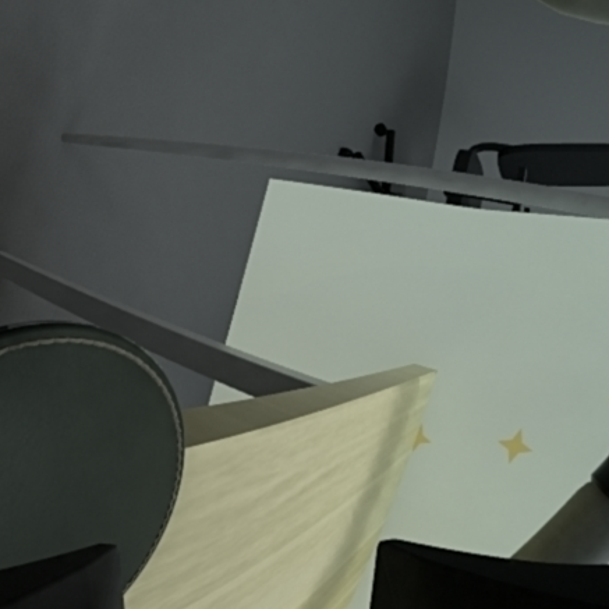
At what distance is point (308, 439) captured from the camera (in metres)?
0.233

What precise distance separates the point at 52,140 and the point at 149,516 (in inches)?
34.42

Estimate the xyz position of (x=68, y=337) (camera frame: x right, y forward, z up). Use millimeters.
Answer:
(-46, 94, -8)

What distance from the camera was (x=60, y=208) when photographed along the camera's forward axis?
87.8 cm

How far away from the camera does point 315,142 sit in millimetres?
1677

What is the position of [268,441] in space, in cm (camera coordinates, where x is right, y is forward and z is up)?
(-1.3, 19.6, -5.4)

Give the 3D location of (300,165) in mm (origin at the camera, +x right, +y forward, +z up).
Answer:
(-4, 611, 170)

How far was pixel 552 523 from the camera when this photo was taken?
0.323 metres

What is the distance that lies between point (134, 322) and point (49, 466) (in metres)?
0.518

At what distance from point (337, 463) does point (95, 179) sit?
2.784 ft

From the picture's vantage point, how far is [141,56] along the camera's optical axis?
0.936m

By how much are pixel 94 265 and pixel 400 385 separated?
814 millimetres

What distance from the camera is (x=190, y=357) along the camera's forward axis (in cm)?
55.2

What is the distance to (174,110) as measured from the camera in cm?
107.0

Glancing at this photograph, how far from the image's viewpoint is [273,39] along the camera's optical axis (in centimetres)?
132.3

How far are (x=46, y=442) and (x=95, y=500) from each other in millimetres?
26

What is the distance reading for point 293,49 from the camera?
55.94 inches
